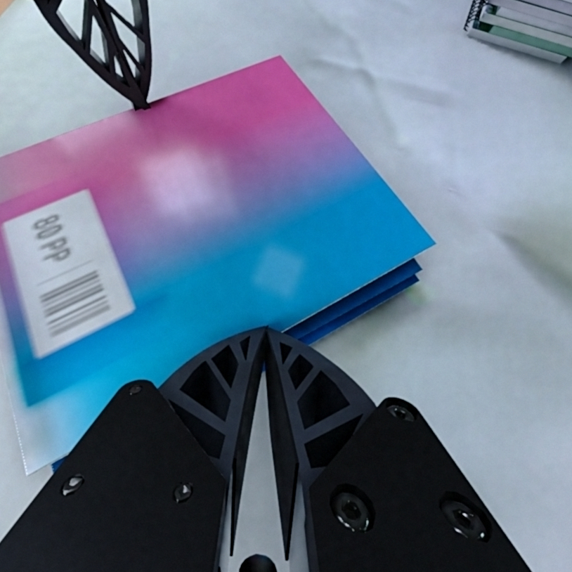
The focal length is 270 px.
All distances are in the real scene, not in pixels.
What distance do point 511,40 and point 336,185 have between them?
0.780 ft

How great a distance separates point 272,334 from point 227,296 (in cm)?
2.8

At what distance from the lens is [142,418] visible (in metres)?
0.05

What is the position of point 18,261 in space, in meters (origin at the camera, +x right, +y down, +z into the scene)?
(-0.126, -0.014, 0.112)

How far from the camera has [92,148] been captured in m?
0.13

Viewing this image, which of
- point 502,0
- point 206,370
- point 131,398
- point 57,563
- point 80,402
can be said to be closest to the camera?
point 57,563

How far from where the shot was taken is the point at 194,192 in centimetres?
13.1

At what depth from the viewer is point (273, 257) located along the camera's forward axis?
12.8cm

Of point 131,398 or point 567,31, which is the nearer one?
point 131,398

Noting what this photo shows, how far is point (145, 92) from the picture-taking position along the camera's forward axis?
0.440 feet

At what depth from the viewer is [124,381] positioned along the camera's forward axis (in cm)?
10.7

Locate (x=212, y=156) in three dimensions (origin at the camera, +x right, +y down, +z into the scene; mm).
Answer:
(-42, -74, 138)

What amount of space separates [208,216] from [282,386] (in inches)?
3.61

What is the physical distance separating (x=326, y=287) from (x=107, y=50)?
154 millimetres

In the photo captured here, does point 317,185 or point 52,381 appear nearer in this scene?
point 52,381

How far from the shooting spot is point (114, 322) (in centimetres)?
11.2

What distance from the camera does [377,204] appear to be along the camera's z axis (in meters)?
0.14

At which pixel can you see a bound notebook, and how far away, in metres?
(553, 35), 0.219 metres
